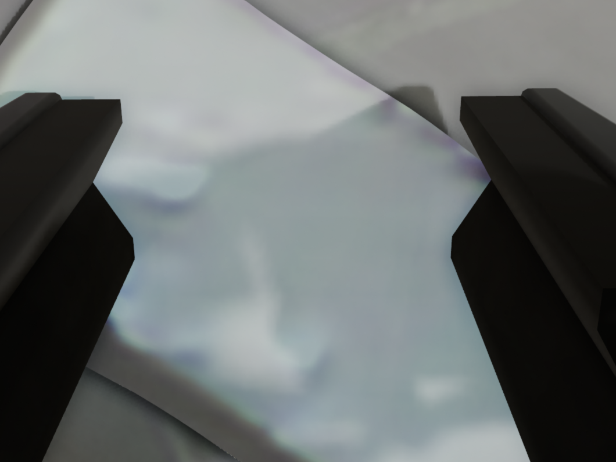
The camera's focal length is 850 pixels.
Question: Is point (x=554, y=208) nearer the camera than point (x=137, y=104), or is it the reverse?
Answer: Point (x=554, y=208)

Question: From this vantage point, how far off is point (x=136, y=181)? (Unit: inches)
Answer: ~4.5 inches

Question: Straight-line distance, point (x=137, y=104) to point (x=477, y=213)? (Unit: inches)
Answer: ~1.9 inches

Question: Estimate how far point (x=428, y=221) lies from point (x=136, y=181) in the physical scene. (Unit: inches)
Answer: ~1.6 inches

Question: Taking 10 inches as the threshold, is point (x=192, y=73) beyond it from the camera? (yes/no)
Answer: No

